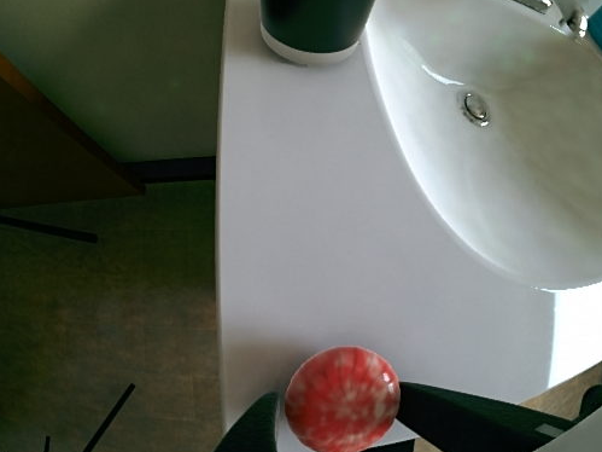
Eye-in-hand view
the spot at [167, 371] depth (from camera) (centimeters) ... 91.3
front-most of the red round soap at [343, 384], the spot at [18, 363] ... red round soap at [343, 384]
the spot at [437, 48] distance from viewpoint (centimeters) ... 31.0
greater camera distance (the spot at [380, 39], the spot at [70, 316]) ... spot at [70, 316]
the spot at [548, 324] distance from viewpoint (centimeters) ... 16.8
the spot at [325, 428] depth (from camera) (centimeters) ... 10.8
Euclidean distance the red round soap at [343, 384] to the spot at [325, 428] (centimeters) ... 2.0
